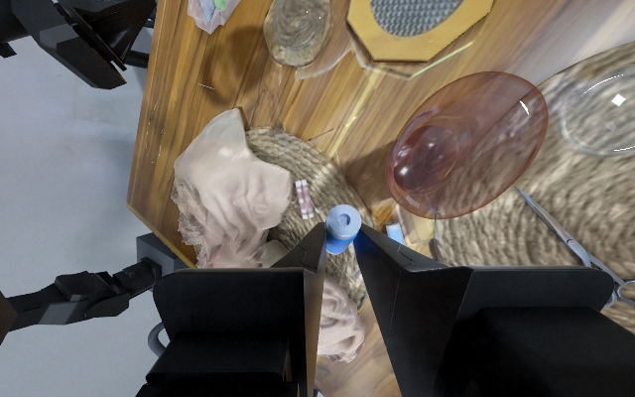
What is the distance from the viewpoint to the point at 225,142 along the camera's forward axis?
0.932 ft

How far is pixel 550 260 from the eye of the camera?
0.608ft

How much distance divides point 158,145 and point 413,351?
49.6 cm

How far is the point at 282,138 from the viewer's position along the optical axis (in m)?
0.27

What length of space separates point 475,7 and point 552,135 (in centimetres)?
13.8

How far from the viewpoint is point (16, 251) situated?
498 mm

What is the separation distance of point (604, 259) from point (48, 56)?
0.90 m

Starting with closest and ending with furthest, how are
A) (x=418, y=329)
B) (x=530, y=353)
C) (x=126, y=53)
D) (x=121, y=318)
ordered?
(x=530, y=353) → (x=418, y=329) → (x=126, y=53) → (x=121, y=318)

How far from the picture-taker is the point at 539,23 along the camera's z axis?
0.16 metres

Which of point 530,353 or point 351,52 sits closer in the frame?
point 530,353

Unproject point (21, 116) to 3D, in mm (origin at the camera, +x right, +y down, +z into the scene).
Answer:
(-621, -172, 388)

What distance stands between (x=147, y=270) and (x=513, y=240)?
65.8 cm

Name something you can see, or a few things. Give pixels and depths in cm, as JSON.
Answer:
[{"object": "blue thread spool", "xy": [342, 221], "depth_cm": 8.9}, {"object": "crumpled beige cloth", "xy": [238, 223], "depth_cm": 26.8}]

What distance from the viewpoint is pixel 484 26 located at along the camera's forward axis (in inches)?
6.95

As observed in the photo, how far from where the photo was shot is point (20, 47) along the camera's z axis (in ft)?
1.13

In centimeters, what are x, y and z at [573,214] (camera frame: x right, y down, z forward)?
(24.1, 1.5, 17.4)

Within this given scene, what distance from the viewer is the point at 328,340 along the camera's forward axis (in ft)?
0.83

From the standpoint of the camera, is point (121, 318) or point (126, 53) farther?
point (121, 318)
